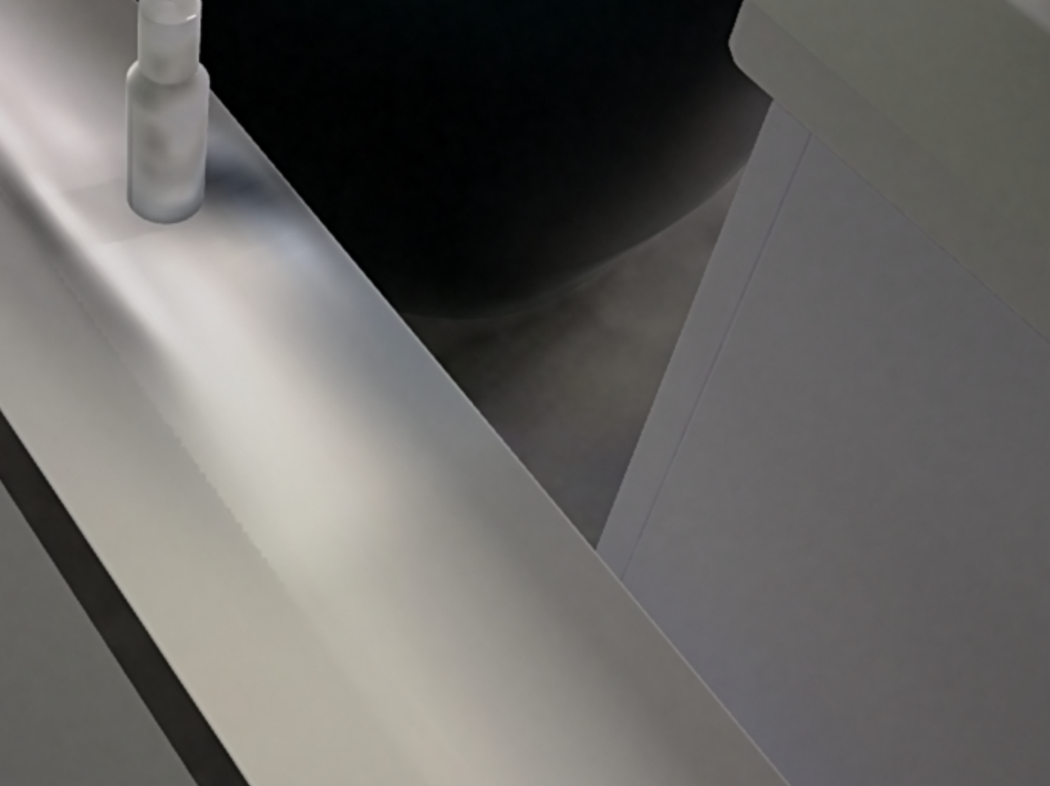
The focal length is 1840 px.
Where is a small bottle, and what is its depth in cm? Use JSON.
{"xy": [169, 48], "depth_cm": 78.9}
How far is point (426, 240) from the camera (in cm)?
126.4
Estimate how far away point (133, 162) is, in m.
0.848
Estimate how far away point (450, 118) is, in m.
1.102
